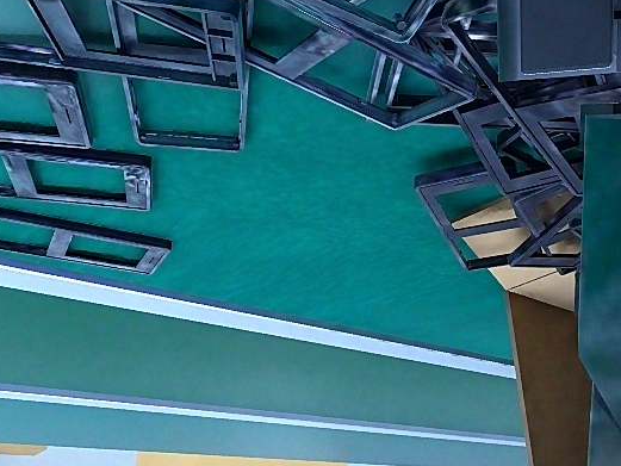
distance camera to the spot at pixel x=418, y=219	40 cm
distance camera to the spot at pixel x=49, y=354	69 cm
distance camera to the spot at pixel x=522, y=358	48 cm
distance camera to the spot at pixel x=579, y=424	49 cm
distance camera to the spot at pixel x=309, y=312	56 cm
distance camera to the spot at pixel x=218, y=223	40 cm
